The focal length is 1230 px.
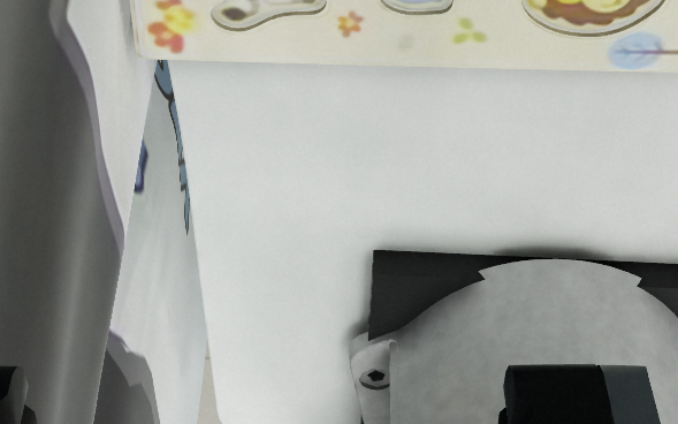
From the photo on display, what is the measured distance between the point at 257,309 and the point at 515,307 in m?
0.131

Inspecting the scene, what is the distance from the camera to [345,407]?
0.661 m

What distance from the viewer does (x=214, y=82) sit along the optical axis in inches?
20.02

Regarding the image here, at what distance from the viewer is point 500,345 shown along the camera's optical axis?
1.778ft

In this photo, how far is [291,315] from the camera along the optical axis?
1.996 ft

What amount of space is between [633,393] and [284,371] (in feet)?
1.700

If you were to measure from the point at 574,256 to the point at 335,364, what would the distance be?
5.50 inches

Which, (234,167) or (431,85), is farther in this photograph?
(234,167)

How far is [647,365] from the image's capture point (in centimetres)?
54.3

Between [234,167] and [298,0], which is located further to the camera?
[234,167]

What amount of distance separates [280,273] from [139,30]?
15.3cm

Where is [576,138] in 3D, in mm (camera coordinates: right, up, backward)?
(101, 31, -524)

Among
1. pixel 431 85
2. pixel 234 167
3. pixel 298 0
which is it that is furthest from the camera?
pixel 234 167

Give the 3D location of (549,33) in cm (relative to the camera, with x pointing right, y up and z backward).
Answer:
(8.2, 6.9, -48.0)

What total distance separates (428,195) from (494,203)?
0.098 feet

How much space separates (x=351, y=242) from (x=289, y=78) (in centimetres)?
9.9

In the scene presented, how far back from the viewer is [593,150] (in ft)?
1.734

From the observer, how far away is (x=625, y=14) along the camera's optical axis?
18.72 inches

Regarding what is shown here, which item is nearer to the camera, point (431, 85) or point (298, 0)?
point (298, 0)

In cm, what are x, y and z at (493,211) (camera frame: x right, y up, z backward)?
(6.9, 0.0, -55.6)

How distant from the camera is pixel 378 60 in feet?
1.611

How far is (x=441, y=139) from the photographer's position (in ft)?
1.729

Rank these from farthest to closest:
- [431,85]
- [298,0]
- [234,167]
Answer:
[234,167] → [431,85] → [298,0]
